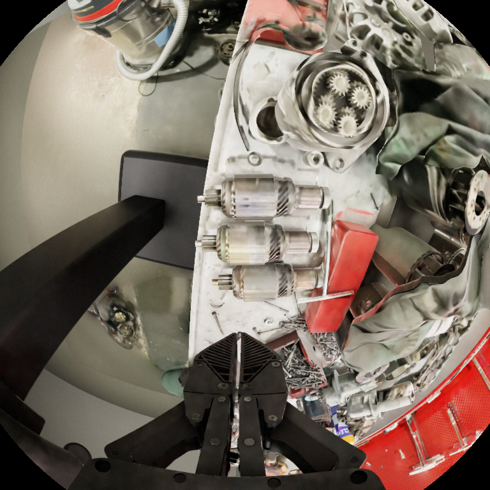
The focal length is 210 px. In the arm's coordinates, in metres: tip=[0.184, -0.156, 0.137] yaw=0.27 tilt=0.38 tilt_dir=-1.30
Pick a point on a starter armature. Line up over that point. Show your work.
Starter armature: at (235, 248)
Where the gripper would land: (241, 264)
Error right in the image ~ -0.005 m
Error up in the image ~ 0.034 m
Image right, in the arm's axes = (cos(yaw), sin(yaw)) = (cos(0.27), sin(0.27)) = (0.964, 0.267)
Image up, in the arm's axes = (-sin(yaw), cos(yaw)) = (-0.267, 0.964)
Move = error right * image right + error up * image up = -0.005 * (0.964, 0.267) + 0.034 * (-0.267, 0.964) = (-0.014, 0.031) m
Goal = tip + move = (0.184, -0.156) + (-0.014, 0.031) = (0.170, -0.125) m
Length of the move = sqrt((-0.014)**2 + 0.031**2) = 0.034 m
Lined up before the move (within 0.02 m)? 0.034 >= 0.02, so no
